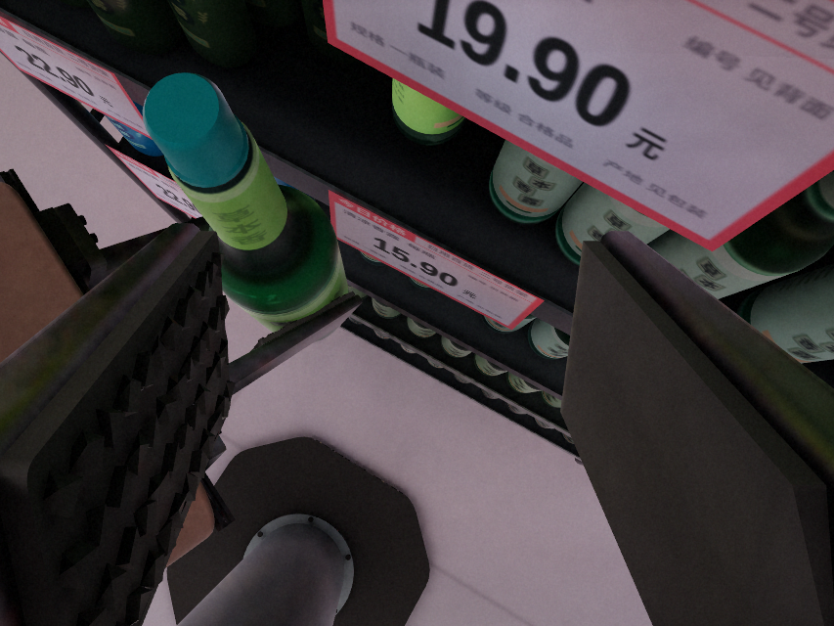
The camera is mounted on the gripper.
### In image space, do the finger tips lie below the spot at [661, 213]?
yes

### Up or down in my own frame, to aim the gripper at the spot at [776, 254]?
down

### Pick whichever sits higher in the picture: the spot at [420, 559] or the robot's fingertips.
the robot's fingertips

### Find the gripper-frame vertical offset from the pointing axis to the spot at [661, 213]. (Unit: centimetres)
2.2 down

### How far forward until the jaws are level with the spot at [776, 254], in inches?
8.1

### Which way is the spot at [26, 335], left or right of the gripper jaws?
left

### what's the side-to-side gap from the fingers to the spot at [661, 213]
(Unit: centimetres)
8.6 right

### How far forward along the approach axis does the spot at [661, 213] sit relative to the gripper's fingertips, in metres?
0.136

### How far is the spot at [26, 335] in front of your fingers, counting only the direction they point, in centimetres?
11.7

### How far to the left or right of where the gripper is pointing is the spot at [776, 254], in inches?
6.5 right

